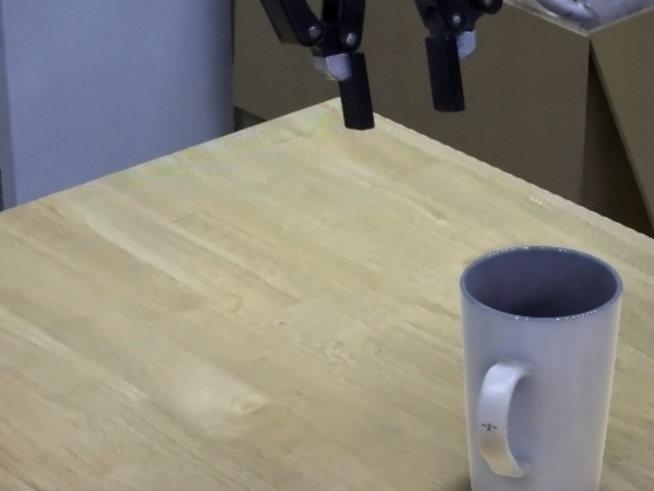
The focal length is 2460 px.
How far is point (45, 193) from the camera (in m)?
2.90
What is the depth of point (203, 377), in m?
1.45
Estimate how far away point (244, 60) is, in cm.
292.1
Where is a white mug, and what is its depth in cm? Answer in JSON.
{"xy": [564, 382], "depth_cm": 126.2}
